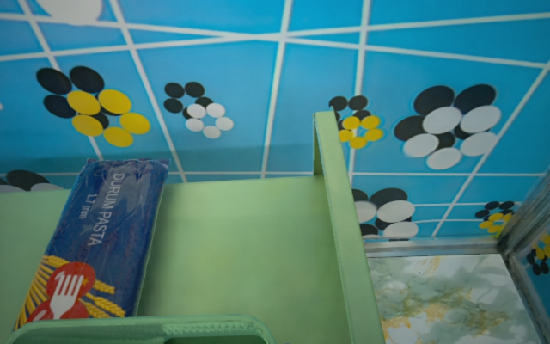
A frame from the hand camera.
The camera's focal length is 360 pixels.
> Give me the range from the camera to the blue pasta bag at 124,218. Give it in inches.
10.0 in
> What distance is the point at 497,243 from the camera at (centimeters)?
59.9 cm
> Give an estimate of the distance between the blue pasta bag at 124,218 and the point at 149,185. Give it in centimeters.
3.3 cm
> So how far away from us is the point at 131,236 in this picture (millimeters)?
246 mm
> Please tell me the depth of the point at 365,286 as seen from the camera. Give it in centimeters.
16.4 cm
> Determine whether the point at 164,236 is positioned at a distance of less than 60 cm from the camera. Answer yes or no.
yes
